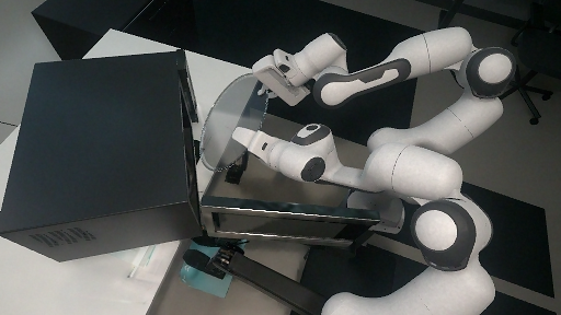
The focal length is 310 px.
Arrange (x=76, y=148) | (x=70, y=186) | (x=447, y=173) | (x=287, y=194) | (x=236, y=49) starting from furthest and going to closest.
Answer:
(x=236, y=49) > (x=287, y=194) > (x=76, y=148) > (x=70, y=186) > (x=447, y=173)

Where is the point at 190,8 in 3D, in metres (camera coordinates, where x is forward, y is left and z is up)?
(2.306, 0.663, 1.097)

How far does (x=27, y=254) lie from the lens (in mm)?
1040

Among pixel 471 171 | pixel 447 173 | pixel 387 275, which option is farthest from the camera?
pixel 471 171

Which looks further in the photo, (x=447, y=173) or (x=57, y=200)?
(x=57, y=200)

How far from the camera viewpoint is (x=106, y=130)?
932mm

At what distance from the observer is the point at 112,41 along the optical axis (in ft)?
5.19

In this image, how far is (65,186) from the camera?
835 millimetres

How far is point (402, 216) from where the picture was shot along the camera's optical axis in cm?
121.4

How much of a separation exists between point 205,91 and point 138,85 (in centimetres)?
46.1

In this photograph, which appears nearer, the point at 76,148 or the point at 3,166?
the point at 76,148

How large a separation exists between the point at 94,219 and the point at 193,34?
203.3 cm

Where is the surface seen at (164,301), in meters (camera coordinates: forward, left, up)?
(1.680, 0.618, -0.770)

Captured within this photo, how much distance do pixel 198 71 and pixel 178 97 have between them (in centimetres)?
56.4

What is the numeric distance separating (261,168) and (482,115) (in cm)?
149.6

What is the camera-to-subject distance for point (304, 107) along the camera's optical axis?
2.45 metres

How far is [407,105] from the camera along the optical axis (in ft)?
8.40

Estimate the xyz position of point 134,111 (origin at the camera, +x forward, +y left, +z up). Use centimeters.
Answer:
(97.6, 45.4, 14.5)

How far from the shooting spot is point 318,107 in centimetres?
246.3

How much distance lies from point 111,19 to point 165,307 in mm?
1610

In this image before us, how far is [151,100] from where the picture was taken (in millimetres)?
1003

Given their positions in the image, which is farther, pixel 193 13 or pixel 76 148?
pixel 193 13

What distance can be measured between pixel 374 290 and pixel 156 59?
50.40 inches
